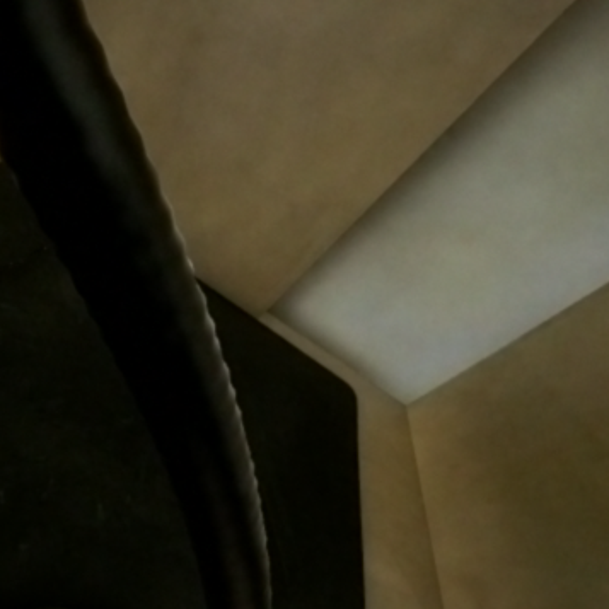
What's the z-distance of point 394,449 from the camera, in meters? ~0.463 meters
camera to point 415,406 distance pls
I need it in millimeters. ~523 millimeters
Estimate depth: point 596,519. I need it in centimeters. ~34.1 centimeters
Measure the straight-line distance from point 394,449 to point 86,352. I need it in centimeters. ~31.1 centimeters
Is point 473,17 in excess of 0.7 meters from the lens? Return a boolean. False
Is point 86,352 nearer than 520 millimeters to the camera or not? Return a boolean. True
